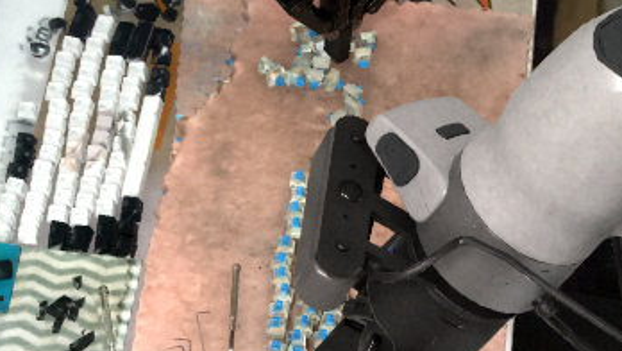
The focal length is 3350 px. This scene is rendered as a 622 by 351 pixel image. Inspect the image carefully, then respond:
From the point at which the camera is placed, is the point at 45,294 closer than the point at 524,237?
No

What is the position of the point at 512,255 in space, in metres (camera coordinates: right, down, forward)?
(0.105, 0.042, 1.750)

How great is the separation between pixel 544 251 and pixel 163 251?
3.031 ft

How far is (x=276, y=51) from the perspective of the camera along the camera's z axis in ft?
9.226

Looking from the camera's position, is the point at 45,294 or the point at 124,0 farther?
the point at 124,0

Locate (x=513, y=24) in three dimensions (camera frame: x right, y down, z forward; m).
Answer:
(0.173, -0.129, 2.854)

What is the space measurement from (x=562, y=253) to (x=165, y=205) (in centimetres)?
95.7

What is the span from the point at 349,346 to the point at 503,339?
0.670 m

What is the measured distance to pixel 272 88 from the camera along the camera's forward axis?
2.780 m

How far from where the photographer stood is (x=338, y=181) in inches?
70.70

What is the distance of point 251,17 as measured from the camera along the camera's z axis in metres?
2.840

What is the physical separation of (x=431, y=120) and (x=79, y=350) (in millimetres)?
793

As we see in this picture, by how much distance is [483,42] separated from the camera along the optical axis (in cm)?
283.6

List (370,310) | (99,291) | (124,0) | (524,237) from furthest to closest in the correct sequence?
1. (124,0)
2. (99,291)
3. (370,310)
4. (524,237)

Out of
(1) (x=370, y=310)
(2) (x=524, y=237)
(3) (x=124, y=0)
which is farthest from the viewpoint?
(3) (x=124, y=0)

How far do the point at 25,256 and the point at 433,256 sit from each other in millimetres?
936

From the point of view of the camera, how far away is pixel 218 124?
9.008ft

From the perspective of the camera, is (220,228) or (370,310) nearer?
(370,310)

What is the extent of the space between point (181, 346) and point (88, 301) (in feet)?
0.280

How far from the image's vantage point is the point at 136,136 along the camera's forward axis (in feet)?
8.932

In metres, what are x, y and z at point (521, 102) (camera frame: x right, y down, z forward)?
(0.108, -0.037, 1.726)

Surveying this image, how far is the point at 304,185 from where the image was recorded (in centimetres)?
268.9

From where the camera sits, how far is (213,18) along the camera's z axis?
2836mm
